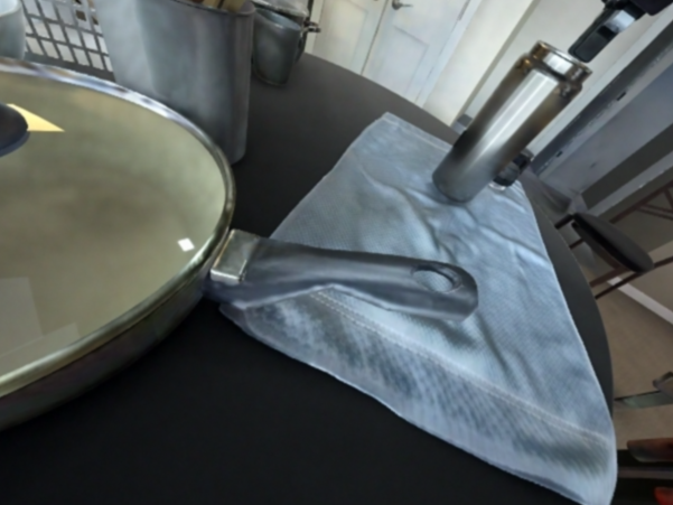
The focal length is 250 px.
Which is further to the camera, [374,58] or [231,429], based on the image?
[374,58]

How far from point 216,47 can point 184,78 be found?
0.04 m

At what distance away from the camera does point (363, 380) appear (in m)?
0.20

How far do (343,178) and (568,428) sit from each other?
0.39 meters

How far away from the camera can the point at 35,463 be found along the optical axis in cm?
13.3

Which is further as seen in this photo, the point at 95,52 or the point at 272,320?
the point at 95,52

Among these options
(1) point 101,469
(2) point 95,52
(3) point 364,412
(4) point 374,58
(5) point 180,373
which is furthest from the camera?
(4) point 374,58

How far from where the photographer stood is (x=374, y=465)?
0.18 metres

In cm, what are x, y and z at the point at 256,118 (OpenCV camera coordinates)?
(-13.3, -22.7, 41.8)

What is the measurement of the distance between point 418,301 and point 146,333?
0.16m

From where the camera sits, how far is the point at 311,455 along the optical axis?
6.67 inches

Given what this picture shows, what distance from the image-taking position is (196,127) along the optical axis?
22.2 centimetres

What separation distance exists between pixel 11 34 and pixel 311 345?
363mm

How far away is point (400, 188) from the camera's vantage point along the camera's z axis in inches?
16.46

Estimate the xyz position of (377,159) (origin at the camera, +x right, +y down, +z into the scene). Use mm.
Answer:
(79, -177, 465)

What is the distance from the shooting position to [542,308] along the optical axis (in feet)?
1.12

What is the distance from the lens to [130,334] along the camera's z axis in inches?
4.81
